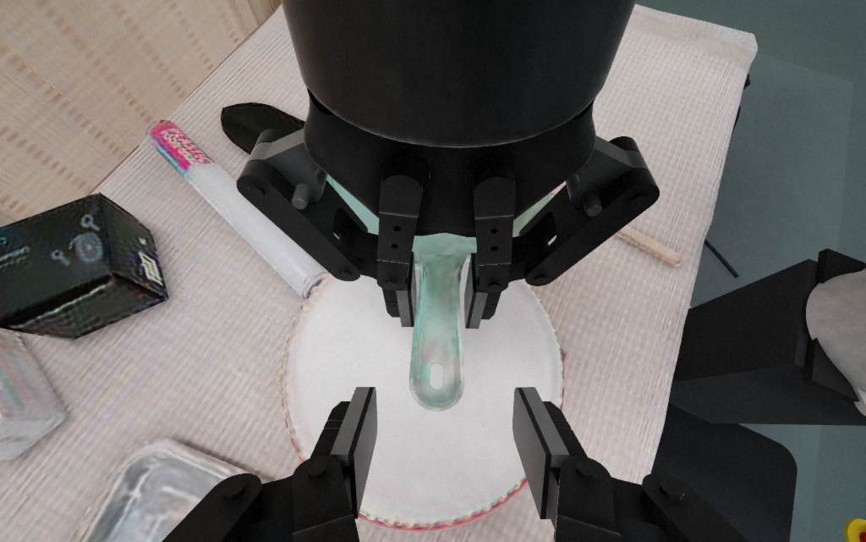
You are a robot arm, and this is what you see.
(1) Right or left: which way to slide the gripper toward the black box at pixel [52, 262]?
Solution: Left
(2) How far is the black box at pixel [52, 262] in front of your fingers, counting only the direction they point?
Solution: Approximately 0.226m
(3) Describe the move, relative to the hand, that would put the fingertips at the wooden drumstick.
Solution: Right 0.231m, then up 0.016m, then forward 0.320m
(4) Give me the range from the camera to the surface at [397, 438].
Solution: Approximately 0.252m
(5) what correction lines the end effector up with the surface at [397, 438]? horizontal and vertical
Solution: Left 0.029m, then down 0.087m
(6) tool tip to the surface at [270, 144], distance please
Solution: Approximately 0.112m
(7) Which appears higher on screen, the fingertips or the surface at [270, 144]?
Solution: The surface at [270, 144]
